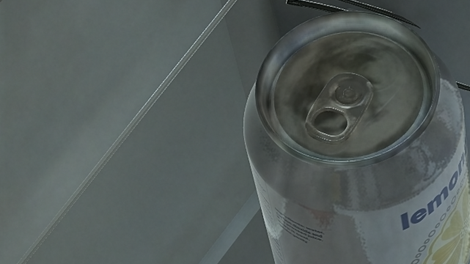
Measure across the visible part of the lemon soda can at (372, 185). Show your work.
Real size ~ 6.4 cm
Edges: (262, 213), (468, 161)
Size in the image = sqrt((468 - 262)**2 + (213 - 161)**2) = 212 px
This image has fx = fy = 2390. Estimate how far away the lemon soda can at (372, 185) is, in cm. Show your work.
Depth = focal length * real size / size in the image = 2390 * 6.4 / 212 = 72.2 cm
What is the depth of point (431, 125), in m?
0.69
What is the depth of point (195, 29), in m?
0.74
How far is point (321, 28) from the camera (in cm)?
71.2
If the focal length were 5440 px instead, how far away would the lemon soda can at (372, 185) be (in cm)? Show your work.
Depth = focal length * real size / size in the image = 5440 * 6.4 / 212 = 164.2 cm
